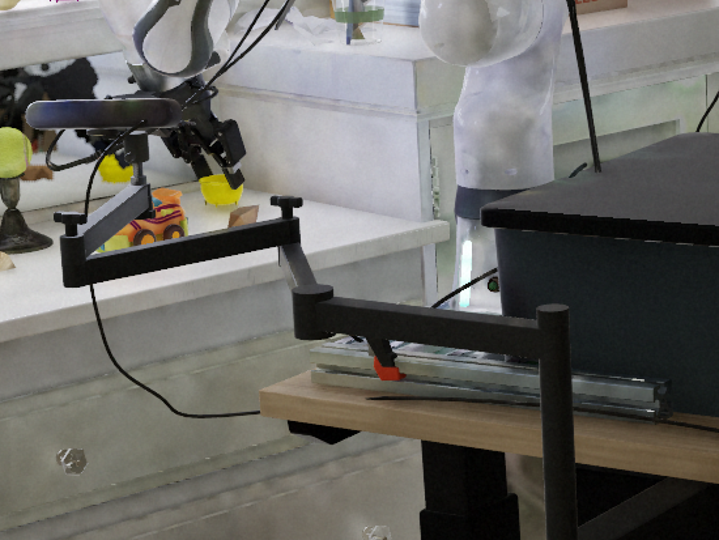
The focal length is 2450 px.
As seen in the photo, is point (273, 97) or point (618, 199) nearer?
point (618, 199)

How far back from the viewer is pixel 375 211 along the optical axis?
3161mm

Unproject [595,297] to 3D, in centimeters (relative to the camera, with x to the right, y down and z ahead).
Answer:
(23.7, 2.8, 247.1)

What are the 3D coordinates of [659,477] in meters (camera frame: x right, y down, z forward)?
(0.308, 0.214, 2.534)

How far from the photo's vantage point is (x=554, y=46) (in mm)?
2742

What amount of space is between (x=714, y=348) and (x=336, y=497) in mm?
765

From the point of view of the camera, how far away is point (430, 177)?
3.087 m

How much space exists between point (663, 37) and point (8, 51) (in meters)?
0.867

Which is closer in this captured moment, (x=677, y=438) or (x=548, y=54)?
(x=677, y=438)

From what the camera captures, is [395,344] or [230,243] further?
[395,344]

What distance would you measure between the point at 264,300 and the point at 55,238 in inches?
13.09

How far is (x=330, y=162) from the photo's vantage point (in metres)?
3.221

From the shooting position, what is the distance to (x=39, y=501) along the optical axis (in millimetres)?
2770

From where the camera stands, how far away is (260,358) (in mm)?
2941

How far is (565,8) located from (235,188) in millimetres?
641

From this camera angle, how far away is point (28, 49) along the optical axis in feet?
10.444

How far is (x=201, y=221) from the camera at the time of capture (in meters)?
3.176
